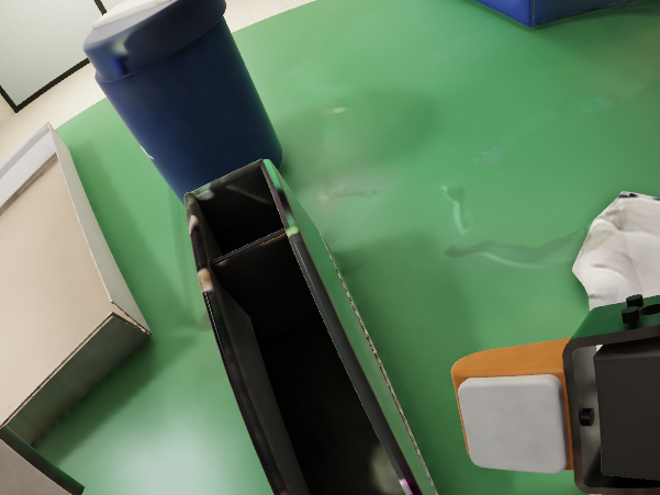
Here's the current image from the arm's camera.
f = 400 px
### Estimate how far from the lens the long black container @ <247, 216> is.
179 millimetres

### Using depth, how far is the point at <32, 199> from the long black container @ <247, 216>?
342 millimetres

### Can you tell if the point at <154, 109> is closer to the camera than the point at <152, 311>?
yes

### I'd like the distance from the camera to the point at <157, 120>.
193 millimetres

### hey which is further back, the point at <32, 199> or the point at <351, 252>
the point at <32, 199>

